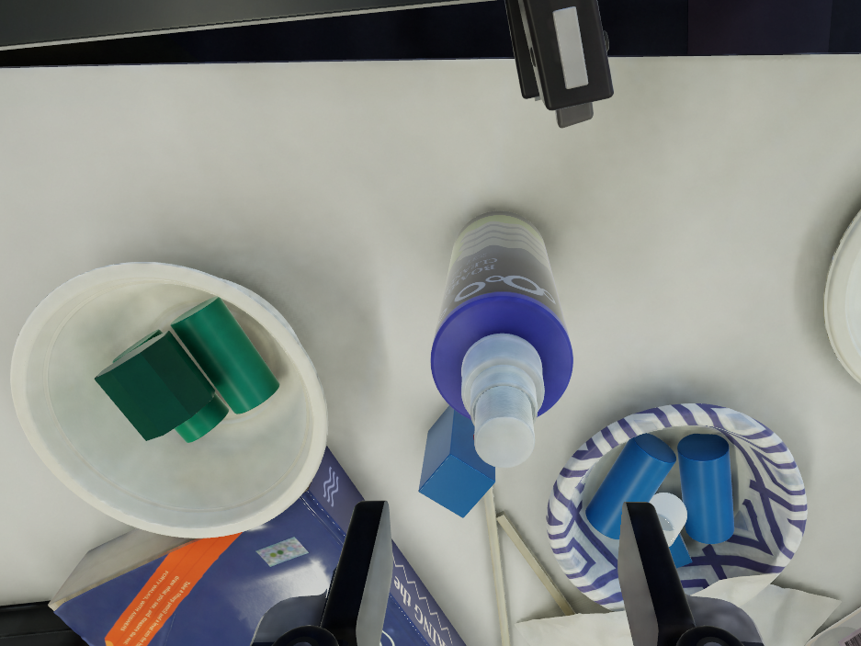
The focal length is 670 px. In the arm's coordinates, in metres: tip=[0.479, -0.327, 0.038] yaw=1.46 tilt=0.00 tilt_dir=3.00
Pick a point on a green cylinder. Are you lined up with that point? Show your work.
Green cylinder: pixel (244, 377)
Going straight down, the gripper lands at: (502, 442)
Gap right in the image ≈ -0.138 m
Gap up in the image ≈ -0.062 m (as if seen from straight overhead; perspective puts the point's pixel above the landing spot)
Image right, in the arm's axes = (cos(yaw), sin(yaw)) = (cos(1.46), sin(1.46)) = (0.111, 0.994)
Image up, in the arm's axes = (-sin(yaw), cos(yaw)) = (-0.994, 0.111)
Move = gap right * image right + gap up * image up = -0.138 * (0.111, 0.994) + (-0.062) * (-0.994, 0.111) = (0.046, -0.144) m
Target = tip + move = (0.479, -0.327) + (0.046, -0.144) = (0.525, -0.471) m
Distance to move = sqrt(0.046^2 + (-0.144)^2) = 0.151 m
Lined up (within 0.02 m)? 0.151 >= 0.02, so no
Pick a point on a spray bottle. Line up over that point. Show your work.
Spray bottle: pixel (495, 304)
Going straight down, the gripper lands at: (502, 442)
Gap right in the image ≈ -0.001 m
Gap up in the image ≈ 0.022 m
Image right, in the arm's axes = (cos(yaw), sin(yaw)) = (cos(1.46), sin(1.46)) = (0.111, 0.994)
Image up, in the arm's axes = (-sin(yaw), cos(yaw)) = (-0.994, 0.111)
Move = gap right * image right + gap up * image up = -0.001 * (0.111, 0.994) + 0.022 * (-0.994, 0.111) = (-0.022, 0.001) m
Target = tip + move = (0.479, -0.327) + (-0.022, 0.001) = (0.457, -0.326) m
Distance to move = sqrt((-0.022)^2 + 0.001^2) = 0.022 m
Lined up before moving (within 0.02 m)? 0.022 >= 0.02, so no
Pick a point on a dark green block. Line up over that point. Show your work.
Dark green block: pixel (155, 382)
Going straight down, the gripper lands at: (502, 442)
Gap right in the image ≈ -0.167 m
Gap up in the image ≈ -0.047 m (as if seen from straight overhead; perspective puts the point's pixel above the landing spot)
Image right, in the arm's axes = (cos(yaw), sin(yaw)) = (cos(1.46), sin(1.46)) = (0.111, 0.994)
Image up, in the arm's axes = (-sin(yaw), cos(yaw)) = (-0.994, 0.111)
Move = gap right * image right + gap up * image up = -0.167 * (0.111, 0.994) + (-0.047) * (-0.994, 0.111) = (0.028, -0.171) m
Target = tip + move = (0.479, -0.327) + (0.028, -0.171) = (0.507, -0.498) m
Distance to move = sqrt(0.028^2 + (-0.171)^2) = 0.173 m
Lined up before moving (within 0.02 m)? 0.173 >= 0.02, so no
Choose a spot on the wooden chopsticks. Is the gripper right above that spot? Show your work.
Wooden chopsticks: pixel (504, 624)
Going straight down, the gripper lands at: (502, 442)
Gap right in the image ≈ 0.003 m
Gap up in the image ≈ -0.261 m
Image right, in the arm's axes = (cos(yaw), sin(yaw)) = (cos(1.46), sin(1.46)) = (0.111, 0.994)
Image up, in the arm's axes = (-sin(yaw), cos(yaw)) = (-0.994, 0.111)
Move = gap right * image right + gap up * image up = 0.003 * (0.111, 0.994) + (-0.261) * (-0.994, 0.111) = (0.260, -0.026) m
Target = tip + move = (0.479, -0.327) + (0.260, -0.026) = (0.739, -0.353) m
Distance to move = sqrt(0.260^2 + (-0.026)^2) = 0.261 m
Lined up (within 0.02 m)? 0.261 >= 0.02, so no
